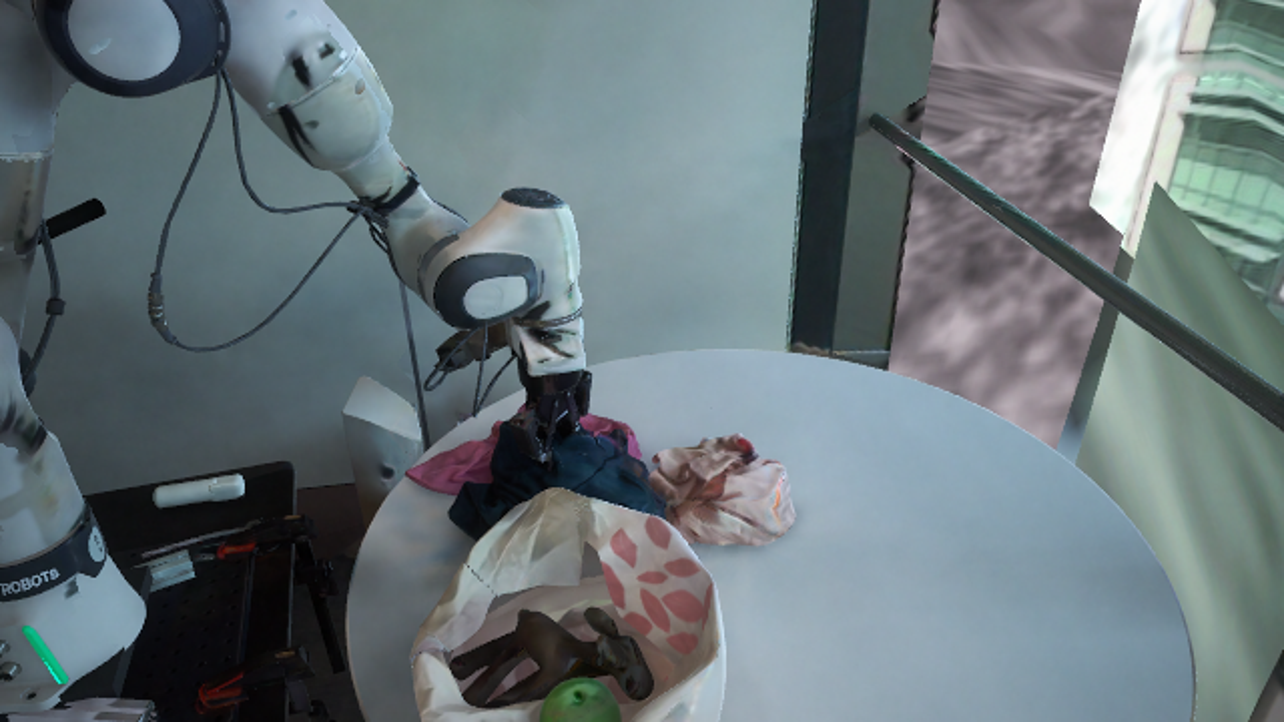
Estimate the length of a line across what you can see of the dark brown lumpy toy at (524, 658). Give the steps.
Real size ≈ 20.5 cm
Endpoints: (449, 662), (641, 652)
Size in the image = √((641 - 449)² + (662 - 652)²) = 192 px
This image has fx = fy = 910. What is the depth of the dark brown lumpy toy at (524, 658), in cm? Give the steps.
Distance = focal length × real size / size in the image = 910 × 20.5 / 192 = 97.2 cm
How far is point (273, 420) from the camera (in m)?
2.341
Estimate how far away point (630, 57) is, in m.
2.038
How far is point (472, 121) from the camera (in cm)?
205.0
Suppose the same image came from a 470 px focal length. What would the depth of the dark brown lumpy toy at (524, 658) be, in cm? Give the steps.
Distance = focal length × real size / size in the image = 470 × 20.5 / 192 = 50.2 cm
